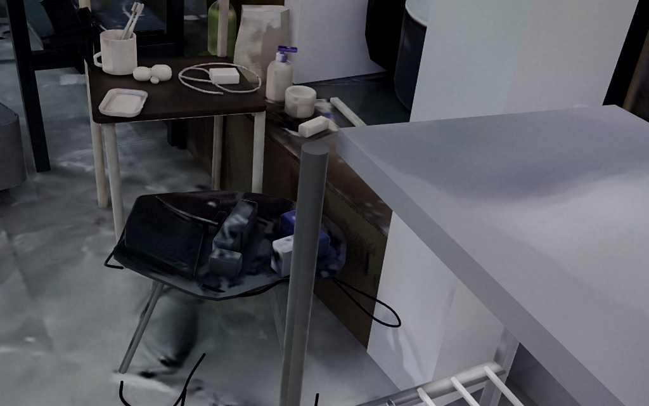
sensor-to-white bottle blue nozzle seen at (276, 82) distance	1.86m
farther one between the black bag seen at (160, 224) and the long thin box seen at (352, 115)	the long thin box
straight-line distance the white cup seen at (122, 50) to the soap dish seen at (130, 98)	0.16m
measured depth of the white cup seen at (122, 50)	1.62m
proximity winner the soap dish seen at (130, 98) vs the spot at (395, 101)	the soap dish seen at (130, 98)
